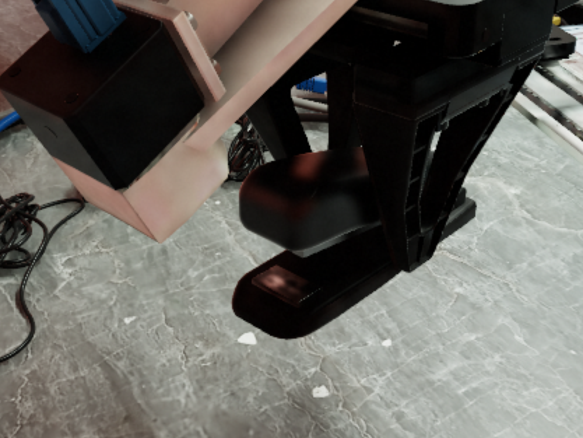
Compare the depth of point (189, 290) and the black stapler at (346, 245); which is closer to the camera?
black stapler at (346, 245)
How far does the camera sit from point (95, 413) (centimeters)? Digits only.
36.6
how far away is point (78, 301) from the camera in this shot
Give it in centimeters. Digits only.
43.3
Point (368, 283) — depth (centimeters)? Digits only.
28.1
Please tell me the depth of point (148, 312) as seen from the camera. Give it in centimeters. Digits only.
42.4
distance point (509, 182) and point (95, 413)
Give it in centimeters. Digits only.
28.0
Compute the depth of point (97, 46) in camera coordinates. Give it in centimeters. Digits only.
18.9
